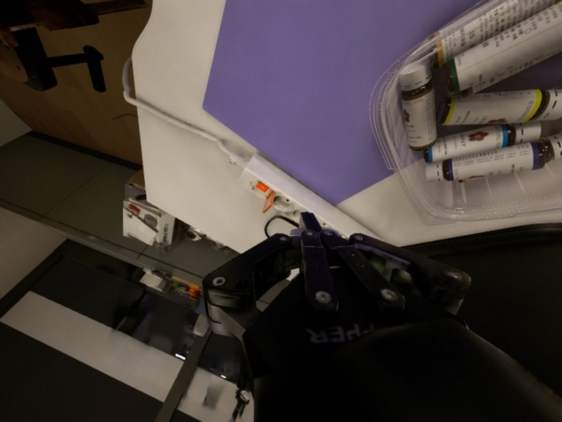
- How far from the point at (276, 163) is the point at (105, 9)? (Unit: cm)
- 35.1 cm
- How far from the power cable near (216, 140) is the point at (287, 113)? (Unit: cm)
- 13.2 cm
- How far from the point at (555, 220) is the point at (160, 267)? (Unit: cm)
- 167.3 cm
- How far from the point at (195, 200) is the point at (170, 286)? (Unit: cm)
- 135.7 cm
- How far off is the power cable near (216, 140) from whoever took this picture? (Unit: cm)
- 31.4 cm
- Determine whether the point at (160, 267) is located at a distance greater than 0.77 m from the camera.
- Yep
